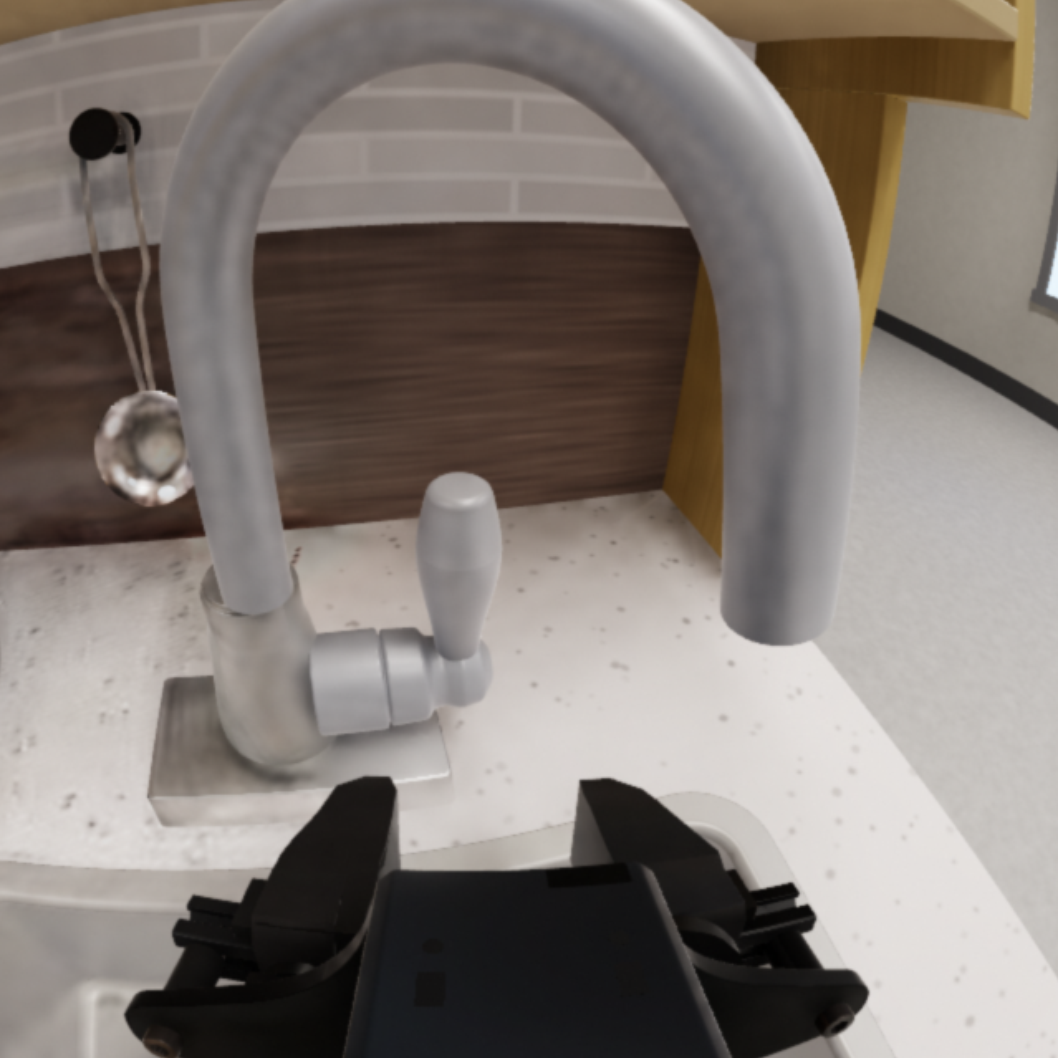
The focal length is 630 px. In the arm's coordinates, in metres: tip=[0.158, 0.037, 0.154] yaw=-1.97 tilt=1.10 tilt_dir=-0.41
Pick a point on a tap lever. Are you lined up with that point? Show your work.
Tap lever: at (444, 568)
Spot straight below the gripper: (472, 961)
Gap right in the image ~ -0.010 m
Gap up in the image ~ 0.051 m
Image right, in the arm's axes = (cos(yaw), sin(yaw)) = (cos(-1.97), sin(-1.97)) = (-0.389, -0.921)
Image up, in the arm's axes = (-sin(yaw), cos(yaw)) = (0.921, -0.389)
Move = gap right * image right + gap up * image up = -0.010 * (-0.389, -0.921) + 0.051 * (0.921, -0.389) = (0.051, -0.011) m
Goal = tip + move = (0.158, 0.037) + (0.051, -0.011) = (0.209, 0.026) m
Length of the move = sqrt(0.051**2 + (-0.011)**2) = 0.052 m
Lined up (within 0.02 m)? 0.052 >= 0.02, so no
